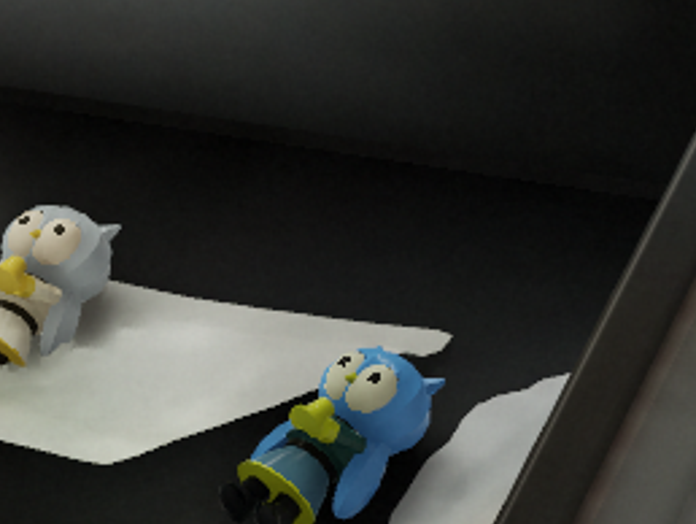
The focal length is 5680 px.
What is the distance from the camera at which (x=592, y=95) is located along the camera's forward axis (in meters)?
1.466

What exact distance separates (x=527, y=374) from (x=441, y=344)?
25 mm

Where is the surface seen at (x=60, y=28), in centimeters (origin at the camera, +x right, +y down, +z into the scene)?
(-7.7, -6.3, 152.2)

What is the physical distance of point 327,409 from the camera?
54.70 inches

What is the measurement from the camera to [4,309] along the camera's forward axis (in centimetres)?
144.7

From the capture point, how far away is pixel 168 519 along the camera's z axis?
1406mm

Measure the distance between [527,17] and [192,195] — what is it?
0.107 m

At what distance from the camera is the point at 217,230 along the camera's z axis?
1489 mm

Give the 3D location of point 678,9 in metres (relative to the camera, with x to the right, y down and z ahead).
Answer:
(0.084, -0.064, 1.437)

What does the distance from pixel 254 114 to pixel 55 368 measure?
4.46 inches

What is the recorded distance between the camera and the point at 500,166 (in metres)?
1.491

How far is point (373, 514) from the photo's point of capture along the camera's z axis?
139.8cm

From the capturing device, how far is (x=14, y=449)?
1434 millimetres

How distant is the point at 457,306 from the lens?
145.4 cm

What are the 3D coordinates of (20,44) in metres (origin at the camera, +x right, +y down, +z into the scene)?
(-0.088, -0.059, 1.532)
